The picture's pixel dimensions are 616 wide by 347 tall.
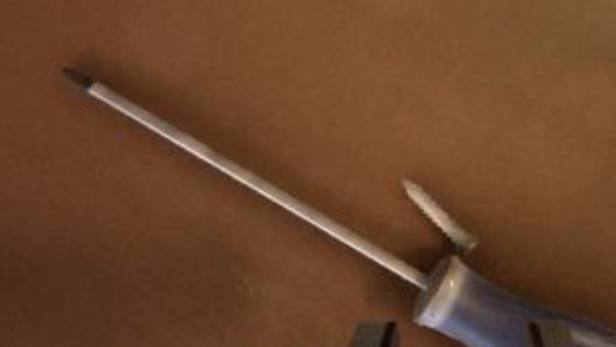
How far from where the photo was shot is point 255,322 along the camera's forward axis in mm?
228

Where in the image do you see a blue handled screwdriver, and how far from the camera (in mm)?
[443,295], 204 mm

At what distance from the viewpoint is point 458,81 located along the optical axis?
213 millimetres

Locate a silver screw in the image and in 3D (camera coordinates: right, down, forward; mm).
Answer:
[466,246], at (40, 19, 214)

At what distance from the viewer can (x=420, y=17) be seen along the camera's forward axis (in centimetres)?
21.1

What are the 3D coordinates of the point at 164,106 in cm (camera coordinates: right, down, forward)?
(-3.5, -1.7, 21.9)

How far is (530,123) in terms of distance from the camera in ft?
0.70

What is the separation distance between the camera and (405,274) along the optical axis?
0.21m

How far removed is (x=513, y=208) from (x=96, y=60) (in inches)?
4.33

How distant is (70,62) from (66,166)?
0.03m

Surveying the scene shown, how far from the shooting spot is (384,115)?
216 millimetres

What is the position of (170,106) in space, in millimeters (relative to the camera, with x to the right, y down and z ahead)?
(-33, -17, 219)

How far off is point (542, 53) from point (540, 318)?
0.07m

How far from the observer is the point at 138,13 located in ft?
0.70

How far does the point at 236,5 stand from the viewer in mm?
213
